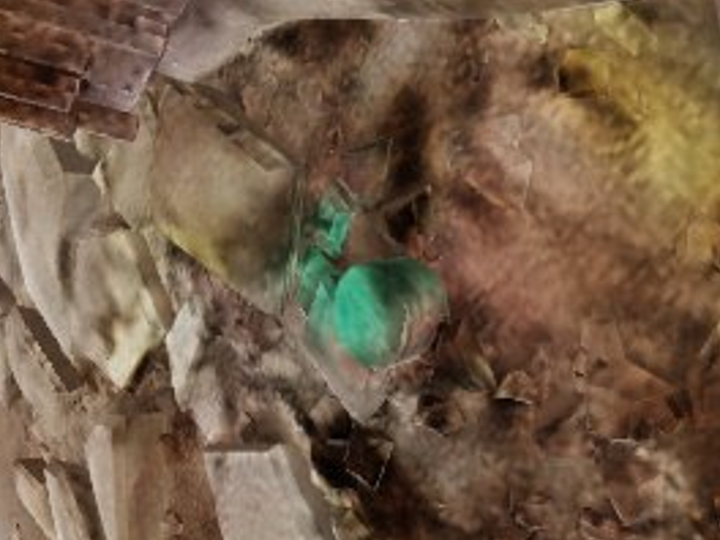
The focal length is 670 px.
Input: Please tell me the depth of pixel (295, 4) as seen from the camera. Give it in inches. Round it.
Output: 6 inches.
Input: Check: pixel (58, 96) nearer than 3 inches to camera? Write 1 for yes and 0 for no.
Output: 0
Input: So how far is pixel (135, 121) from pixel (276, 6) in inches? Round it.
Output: 2 inches.
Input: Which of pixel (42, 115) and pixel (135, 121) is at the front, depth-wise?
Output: Pixel (42, 115).
